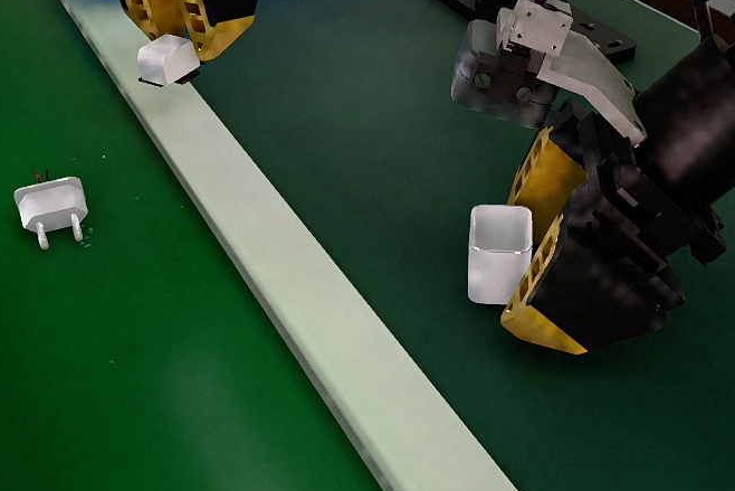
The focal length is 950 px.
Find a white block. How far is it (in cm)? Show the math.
Pixel: (170, 64)
Edge pixels: (138, 79), (194, 48)
Size in pixels = √((194 - 138)² + (79 - 48)²) = 64 px
Physical size ≈ 4.0 cm
Distance from the camera = focal length · physical size / size in pixels = 950 · 4.0 / 64 = 59.4 cm
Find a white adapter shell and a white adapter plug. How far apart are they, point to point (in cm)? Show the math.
White adapter shell: pixel (513, 227), depth ≈ 47.0 cm
White adapter plug: pixel (46, 200), depth ≈ 51.6 cm
Difference in the image plane ≈ 24.9 cm
Depth difference = 51.6 - 47.0 = 4.6 cm
Total distance = √(difference in the image plane² + depth difference²) = √(24.9² + 4.6²) = 25.3 cm
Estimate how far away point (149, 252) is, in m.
0.506
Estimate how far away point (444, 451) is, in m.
0.380
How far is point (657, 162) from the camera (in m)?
0.390
